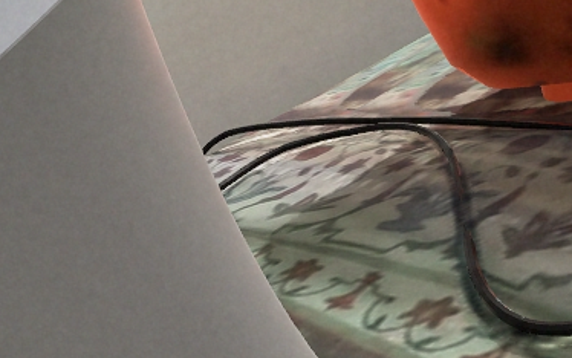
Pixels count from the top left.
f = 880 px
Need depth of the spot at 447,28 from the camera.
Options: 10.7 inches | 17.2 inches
17.2 inches
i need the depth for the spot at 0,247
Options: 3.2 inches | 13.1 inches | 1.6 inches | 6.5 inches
3.2 inches
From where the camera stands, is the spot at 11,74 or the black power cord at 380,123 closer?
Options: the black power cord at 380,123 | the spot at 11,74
the spot at 11,74
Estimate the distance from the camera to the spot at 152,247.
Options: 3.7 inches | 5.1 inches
3.7 inches
